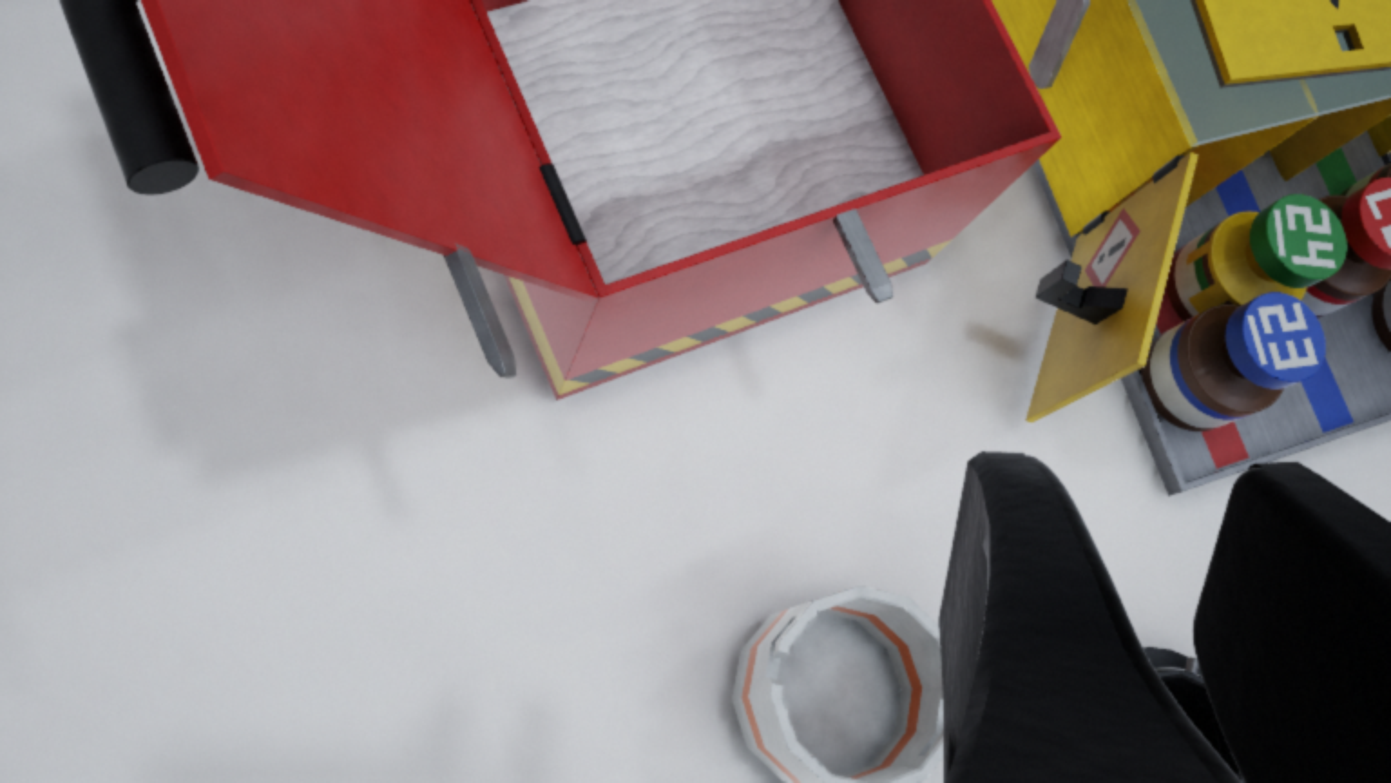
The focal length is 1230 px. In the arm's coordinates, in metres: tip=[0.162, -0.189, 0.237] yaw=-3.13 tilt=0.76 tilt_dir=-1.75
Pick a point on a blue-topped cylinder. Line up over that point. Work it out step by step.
Blue-topped cylinder: pixel (1183, 367)
Where the gripper would land: (615, 688)
Error right in the image ≈ 0.199 m
Error up in the image ≈ 0.124 m
Image right, in the arm's axes = (cos(yaw), sin(yaw)) = (cos(-3.13), sin(-3.13)) = (-1.000, -0.012)
Image up, in the arm's axes = (-sin(yaw), cos(yaw)) = (0.012, -1.000)
Move = error right × image right + error up × image up = 0.199 × (-1.000, -0.012) + 0.124 × (0.012, -1.000) = (-0.198, -0.126) m
Target = tip + move = (0.162, -0.189) + (-0.198, -0.126) = (-0.036, -0.315) m
Length of the move = √((-0.198)² + (-0.126)²) = 0.235 m
Lined up to begin with (within 0.02 m)? 0.235 ≥ 0.02, so no
